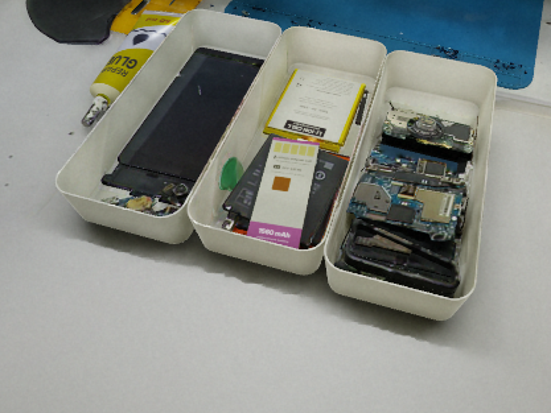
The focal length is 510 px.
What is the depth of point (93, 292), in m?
0.318
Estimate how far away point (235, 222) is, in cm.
35.0
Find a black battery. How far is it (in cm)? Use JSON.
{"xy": [321, 184], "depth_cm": 35.6}
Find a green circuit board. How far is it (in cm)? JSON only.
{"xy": [394, 122], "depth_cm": 38.9}
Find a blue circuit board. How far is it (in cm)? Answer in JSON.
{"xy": [426, 193], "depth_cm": 34.0}
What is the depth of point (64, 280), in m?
0.322
